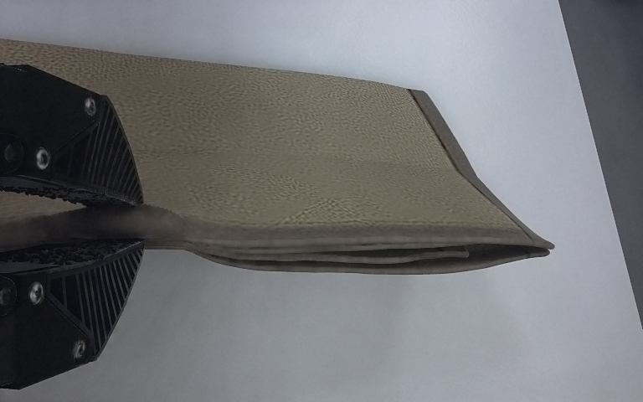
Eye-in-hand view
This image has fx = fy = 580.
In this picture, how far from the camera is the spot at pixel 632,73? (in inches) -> 71.0
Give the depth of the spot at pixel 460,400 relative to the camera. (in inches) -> 13.8
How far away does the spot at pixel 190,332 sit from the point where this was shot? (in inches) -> 11.9
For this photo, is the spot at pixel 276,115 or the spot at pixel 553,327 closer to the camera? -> spot at pixel 276,115
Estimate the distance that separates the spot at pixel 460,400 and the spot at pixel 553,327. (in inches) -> 3.6
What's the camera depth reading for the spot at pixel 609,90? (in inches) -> 68.4
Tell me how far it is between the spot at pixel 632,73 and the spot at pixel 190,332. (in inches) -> 74.1
